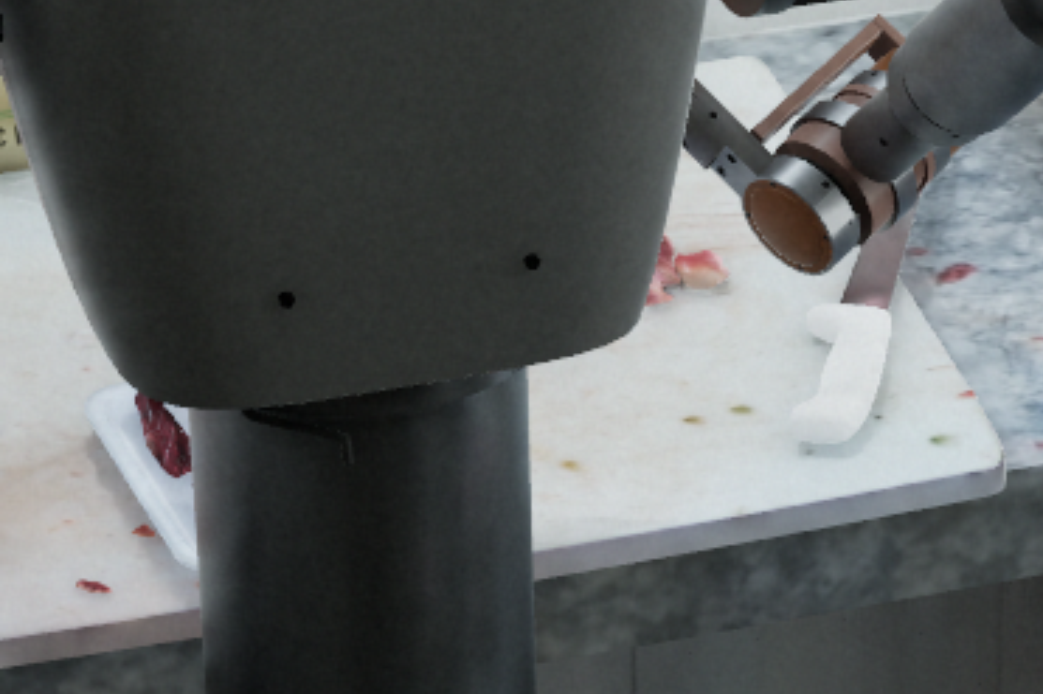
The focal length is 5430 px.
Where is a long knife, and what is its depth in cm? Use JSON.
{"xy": [850, 366], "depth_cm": 294.9}
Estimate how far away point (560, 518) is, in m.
2.866
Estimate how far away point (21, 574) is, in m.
2.824
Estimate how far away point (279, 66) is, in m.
2.288
